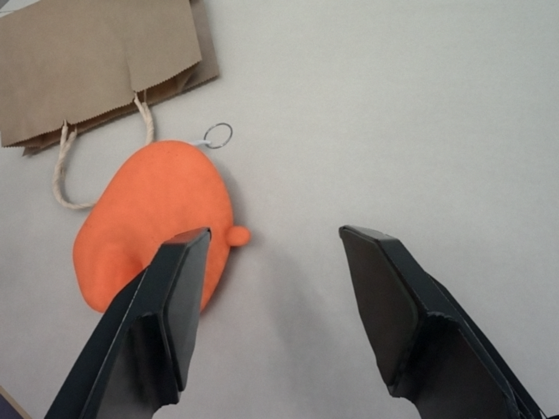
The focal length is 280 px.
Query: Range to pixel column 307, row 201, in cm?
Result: 16.8 centimetres
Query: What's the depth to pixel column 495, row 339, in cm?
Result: 11.6 centimetres
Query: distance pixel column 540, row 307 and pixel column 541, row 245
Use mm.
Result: 28 millimetres
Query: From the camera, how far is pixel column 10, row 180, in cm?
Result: 27.4 centimetres
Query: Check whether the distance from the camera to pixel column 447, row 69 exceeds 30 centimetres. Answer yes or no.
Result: no
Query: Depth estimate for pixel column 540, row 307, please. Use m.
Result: 0.116 metres
